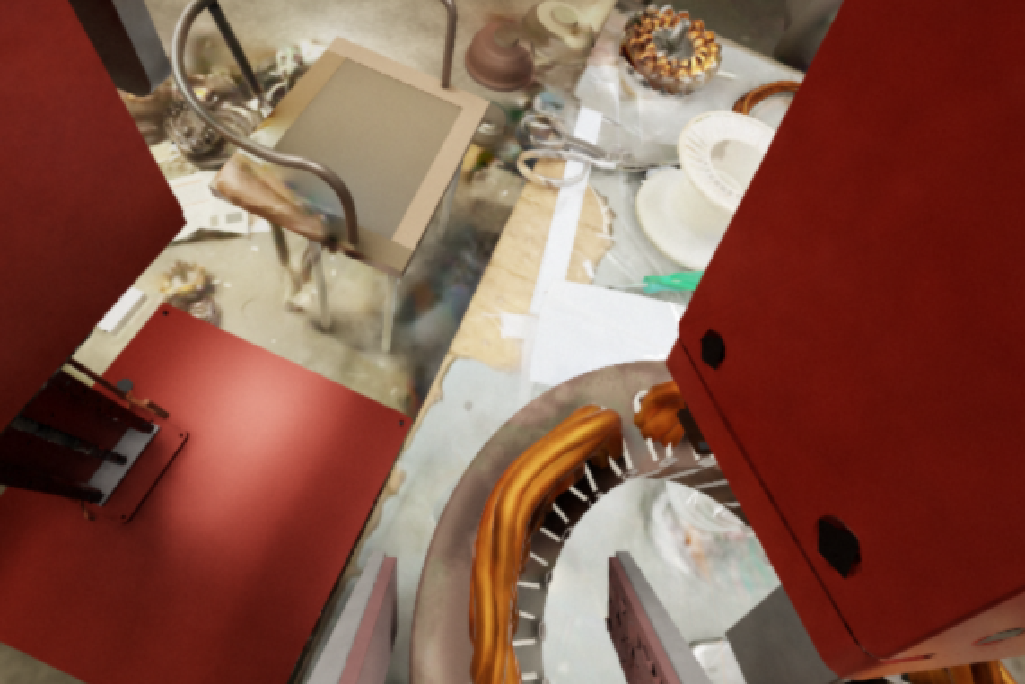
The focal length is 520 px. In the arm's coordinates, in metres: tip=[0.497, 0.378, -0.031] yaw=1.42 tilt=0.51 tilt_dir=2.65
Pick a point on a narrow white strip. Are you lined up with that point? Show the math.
Narrow white strip: pixel (551, 252)
Where the gripper would land: (493, 590)
Gap right in the image ≈ 0.121 m
Gap up in the image ≈ 0.284 m
Image right, in the arm's axes = (cos(yaw), sin(yaw)) = (cos(1.42), sin(1.42)) = (0.150, 0.989)
Image up, in the arm's axes = (-sin(yaw), cos(yaw)) = (-0.989, 0.150)
Move = gap right · image right + gap up · image up = 0.121 · (0.150, 0.989) + 0.284 · (-0.989, 0.150) = (-0.263, 0.162) m
Target = tip + move = (0.497, 0.378) + (-0.263, 0.162) = (0.234, 0.540) m
Length of the move = √((-0.263)² + 0.162²) = 0.309 m
Lined up (within 0.02 m)? 0.309 ≥ 0.02, so no
